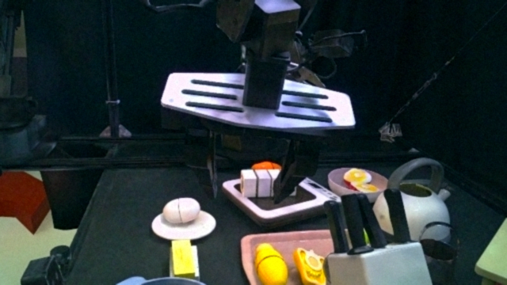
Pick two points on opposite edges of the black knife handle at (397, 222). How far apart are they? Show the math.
Actual size ≈ 5.5 cm
Edges: (394, 187), (399, 244)
Size in pixels = sqrt((399 - 394)^2 + (244 - 187)^2) = 57 px
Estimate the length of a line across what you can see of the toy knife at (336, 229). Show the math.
Actual size ≈ 5.4 cm
Edges: (329, 200), (342, 253)
Size in pixels = sqrt((342 - 329)^2 + (253 - 200)^2) = 55 px
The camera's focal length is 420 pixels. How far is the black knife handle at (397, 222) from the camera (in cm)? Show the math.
Distance = focal length * actual size / size in pixels = 420 * 5.5 / 57 = 40.5 cm
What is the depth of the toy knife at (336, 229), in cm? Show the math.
Distance = focal length * actual size / size in pixels = 420 * 5.4 / 55 = 41.2 cm
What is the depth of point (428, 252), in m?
0.610
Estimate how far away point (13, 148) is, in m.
0.857
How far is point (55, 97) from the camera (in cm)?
106.4
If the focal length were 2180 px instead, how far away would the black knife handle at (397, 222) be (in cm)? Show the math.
Distance = focal length * actual size / size in pixels = 2180 * 5.5 / 57 = 210.4 cm
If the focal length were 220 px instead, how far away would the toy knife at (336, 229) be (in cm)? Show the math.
Distance = focal length * actual size / size in pixels = 220 * 5.4 / 55 = 21.6 cm
